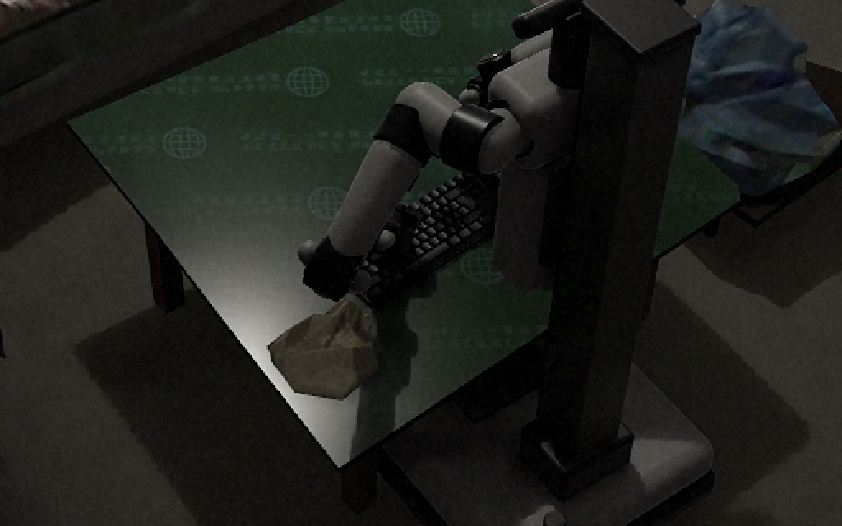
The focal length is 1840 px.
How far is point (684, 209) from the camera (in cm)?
329.3
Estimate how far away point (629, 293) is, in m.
2.818
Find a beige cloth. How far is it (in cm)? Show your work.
Pixel: (341, 352)
Endpoints: (288, 383), (371, 327)
Size in the image = sqrt((371 - 288)^2 + (383 - 327)^2) = 100 px
Real size: about 17.0 cm
Depth = focal length * real size / size in the image = 1840 * 17.0 / 100 = 312.8 cm
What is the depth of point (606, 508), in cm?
315.7
